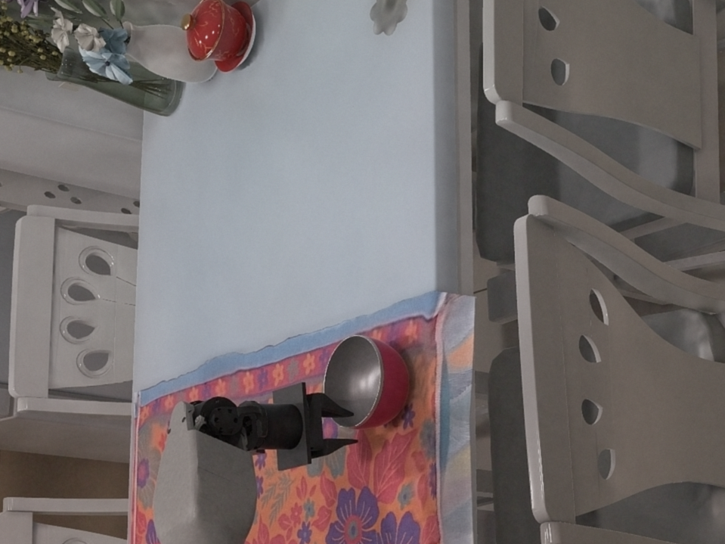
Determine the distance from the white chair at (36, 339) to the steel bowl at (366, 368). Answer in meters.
The distance is about 0.82 m.
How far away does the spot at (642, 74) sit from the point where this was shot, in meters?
2.01 m or so.
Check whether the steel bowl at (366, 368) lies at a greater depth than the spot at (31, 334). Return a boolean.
false
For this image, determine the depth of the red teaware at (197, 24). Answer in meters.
Maybe 2.38 m.
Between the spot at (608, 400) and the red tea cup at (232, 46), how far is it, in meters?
It comes to 1.01 m.
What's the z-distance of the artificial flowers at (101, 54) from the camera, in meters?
The camera is 2.40 m from the artificial flowers at (101, 54).
